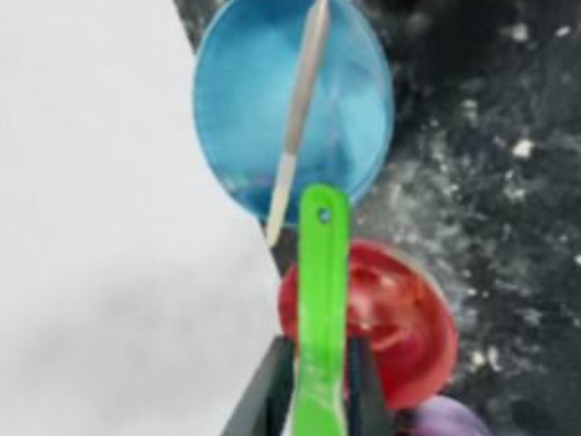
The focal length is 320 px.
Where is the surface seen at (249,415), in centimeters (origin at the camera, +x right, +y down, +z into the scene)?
(-0.9, 5.3, 8.7)

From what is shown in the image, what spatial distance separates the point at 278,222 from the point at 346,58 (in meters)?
0.10

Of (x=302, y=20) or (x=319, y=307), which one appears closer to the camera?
(x=319, y=307)

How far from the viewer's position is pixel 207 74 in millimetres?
175

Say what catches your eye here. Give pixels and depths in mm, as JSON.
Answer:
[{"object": "green plastic spatula", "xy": [319, 394], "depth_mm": 133}]

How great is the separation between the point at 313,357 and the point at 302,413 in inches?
1.29

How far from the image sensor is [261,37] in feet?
0.57

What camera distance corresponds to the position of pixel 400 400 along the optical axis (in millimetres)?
187

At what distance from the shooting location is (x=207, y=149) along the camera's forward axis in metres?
0.18

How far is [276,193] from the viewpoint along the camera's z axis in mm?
161

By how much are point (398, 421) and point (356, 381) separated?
12.0 centimetres

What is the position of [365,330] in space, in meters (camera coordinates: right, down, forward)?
(0.059, 0.084, 0.226)

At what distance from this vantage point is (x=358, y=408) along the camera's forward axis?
3.55 inches

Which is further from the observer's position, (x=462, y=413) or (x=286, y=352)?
(x=462, y=413)

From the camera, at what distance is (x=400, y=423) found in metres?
0.18

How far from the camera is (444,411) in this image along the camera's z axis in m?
0.18

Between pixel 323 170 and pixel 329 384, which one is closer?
pixel 329 384

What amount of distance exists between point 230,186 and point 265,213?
2.5 cm
